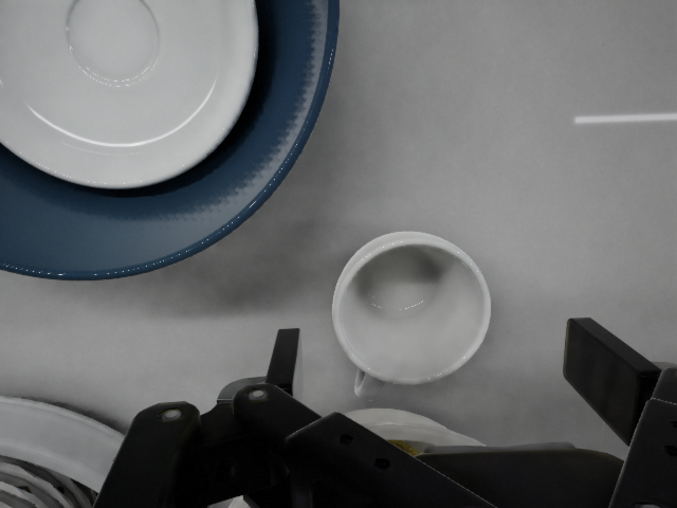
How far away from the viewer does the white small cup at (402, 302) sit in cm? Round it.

roughly 23cm

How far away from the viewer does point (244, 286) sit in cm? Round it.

roughly 24cm

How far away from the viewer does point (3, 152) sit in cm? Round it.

roughly 20cm

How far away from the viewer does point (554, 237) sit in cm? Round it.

roughly 23cm

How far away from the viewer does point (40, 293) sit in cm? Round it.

roughly 23cm

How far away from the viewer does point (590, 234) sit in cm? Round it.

roughly 23cm

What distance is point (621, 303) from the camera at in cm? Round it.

roughly 24cm

